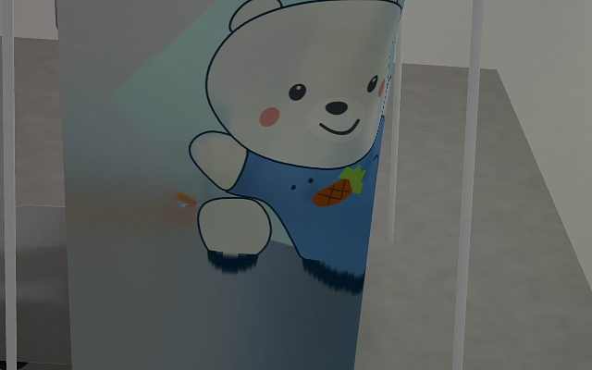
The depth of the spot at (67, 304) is 9 feet.
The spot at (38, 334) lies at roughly 9 feet from the camera.
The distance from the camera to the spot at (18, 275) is 9 feet.
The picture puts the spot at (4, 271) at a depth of 9 feet.
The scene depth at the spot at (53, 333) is 9 feet.
